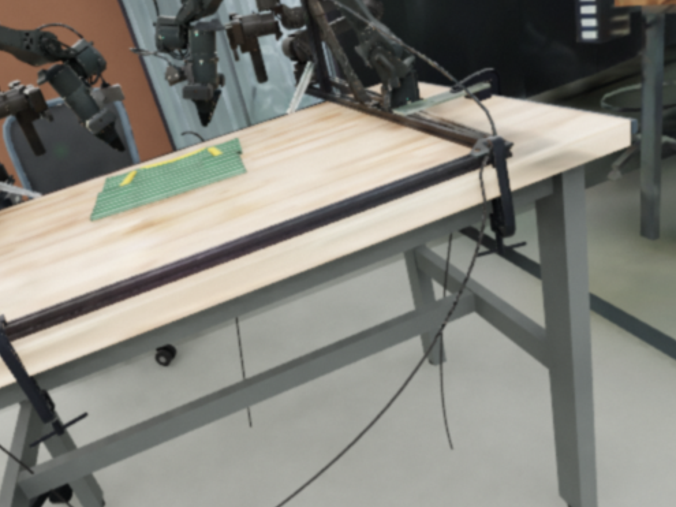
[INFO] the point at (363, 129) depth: 1.15 m
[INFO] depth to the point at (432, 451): 1.52 m
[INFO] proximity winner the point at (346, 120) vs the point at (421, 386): The point at (346, 120)
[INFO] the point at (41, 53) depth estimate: 1.10 m
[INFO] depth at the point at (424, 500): 1.39 m
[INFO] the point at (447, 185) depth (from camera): 0.80 m
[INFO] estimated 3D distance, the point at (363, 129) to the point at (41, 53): 0.65 m
